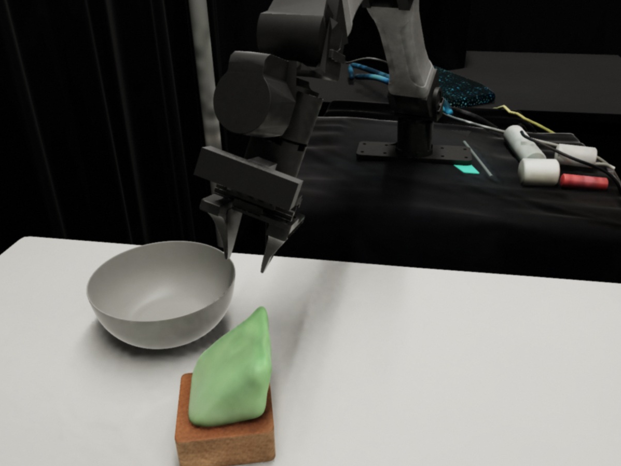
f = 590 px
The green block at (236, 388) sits 51.4 cm from the camera.
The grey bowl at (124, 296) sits 74.6 cm from the camera.
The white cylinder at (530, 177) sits 93.4 cm from the camera.
